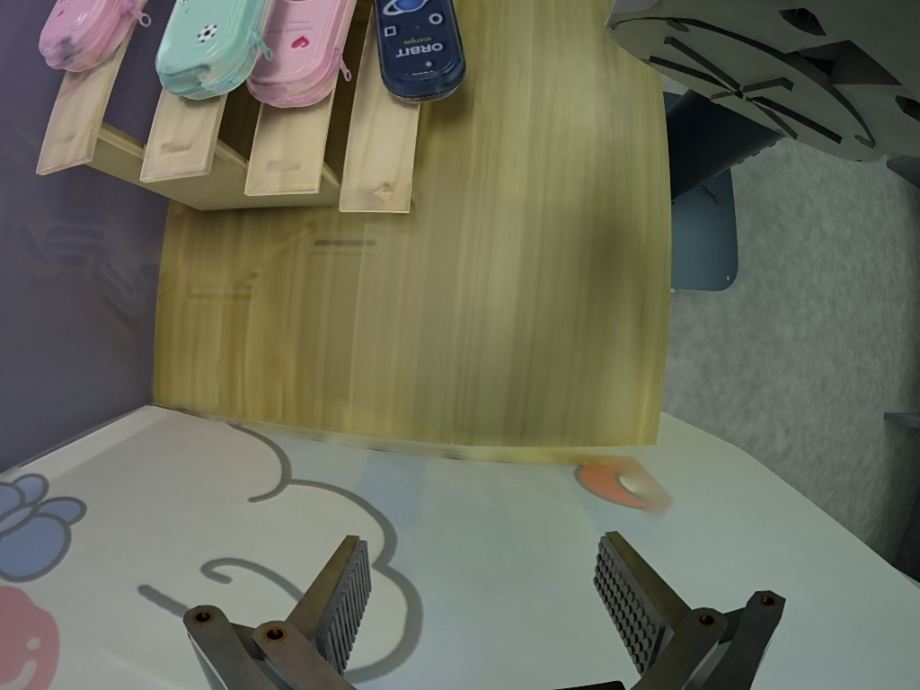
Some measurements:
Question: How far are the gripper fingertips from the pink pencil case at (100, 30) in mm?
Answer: 364

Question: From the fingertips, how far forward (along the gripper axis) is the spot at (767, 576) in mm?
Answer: 74

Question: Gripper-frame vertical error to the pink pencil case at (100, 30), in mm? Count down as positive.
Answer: -277

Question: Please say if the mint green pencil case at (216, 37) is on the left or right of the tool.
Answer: left

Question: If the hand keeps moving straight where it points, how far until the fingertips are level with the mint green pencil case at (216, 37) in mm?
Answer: 52

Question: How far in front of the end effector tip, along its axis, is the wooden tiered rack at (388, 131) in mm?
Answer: 215

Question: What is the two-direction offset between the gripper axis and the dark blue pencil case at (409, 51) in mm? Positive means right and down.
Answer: -52, -323

